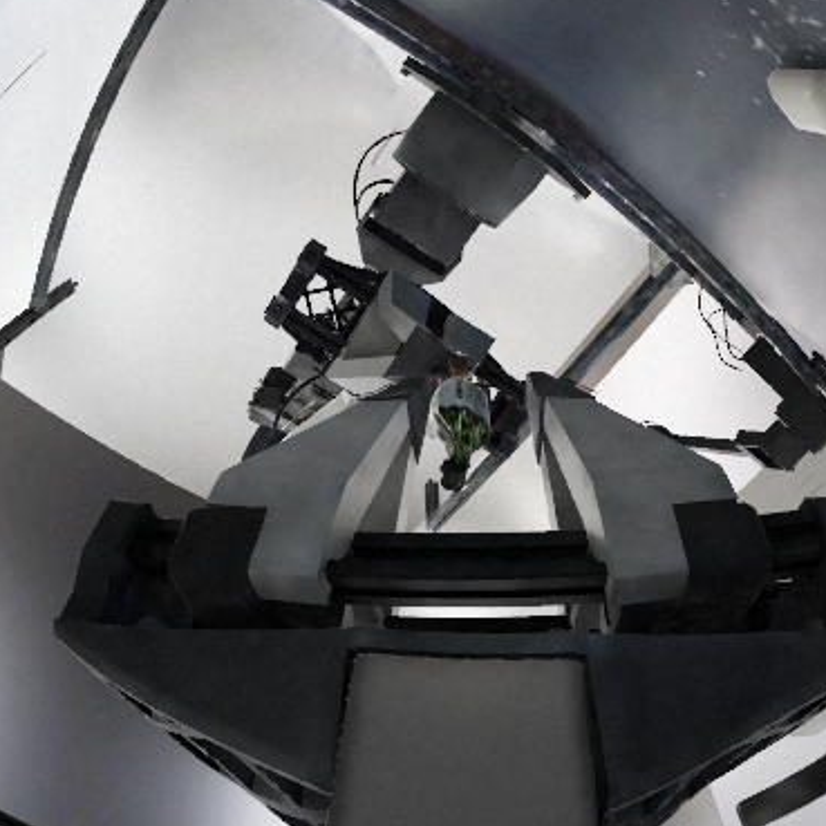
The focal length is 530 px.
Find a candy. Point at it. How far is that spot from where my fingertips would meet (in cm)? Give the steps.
Where the fingertips would meet: pixel (478, 396), depth ≈ 16.0 cm
Candy: pixel (471, 428), depth ≈ 15.8 cm
Forward = object depth - fingertip depth = 15.8 - 16.0 = -0.2 cm
Right of the fingertips ≈ -0.2 cm
Down from the fingertips ≈ 1.0 cm
Straight-line distance = √(forward² + right² + down²) = √((-0.2)² + (-0.2)² + 1.0²) = 1.0 cm
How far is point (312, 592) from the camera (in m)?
0.07
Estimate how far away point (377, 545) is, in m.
0.09
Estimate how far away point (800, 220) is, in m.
0.19
